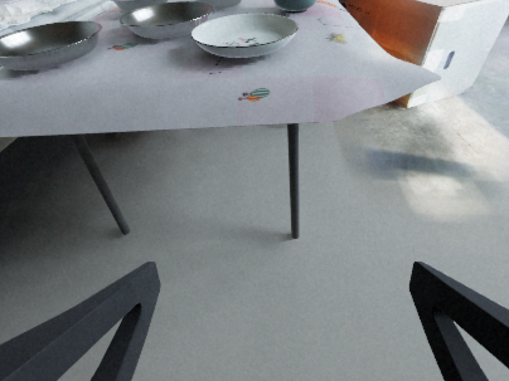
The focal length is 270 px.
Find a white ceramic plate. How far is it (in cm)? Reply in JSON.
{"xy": [245, 30], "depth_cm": 50.5}
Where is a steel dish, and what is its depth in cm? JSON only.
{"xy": [160, 19], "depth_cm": 60.9}
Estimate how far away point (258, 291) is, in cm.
60.0
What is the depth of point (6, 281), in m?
0.650
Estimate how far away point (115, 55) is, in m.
0.465
